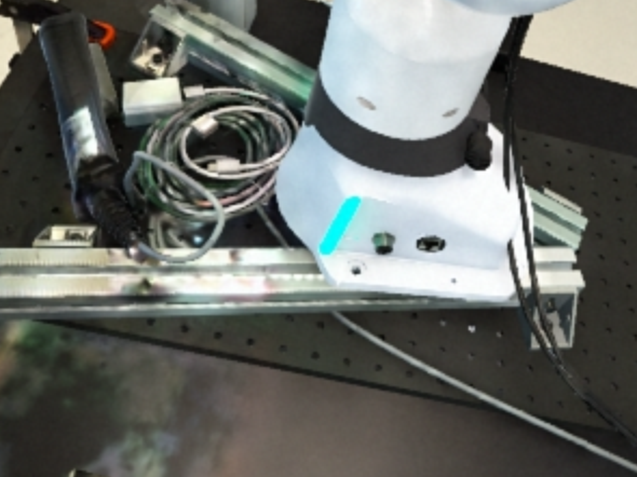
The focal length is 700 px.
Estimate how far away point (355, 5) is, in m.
0.401
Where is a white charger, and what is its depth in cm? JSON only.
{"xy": [163, 100], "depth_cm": 63.2}
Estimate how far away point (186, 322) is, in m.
0.534
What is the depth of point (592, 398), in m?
0.521
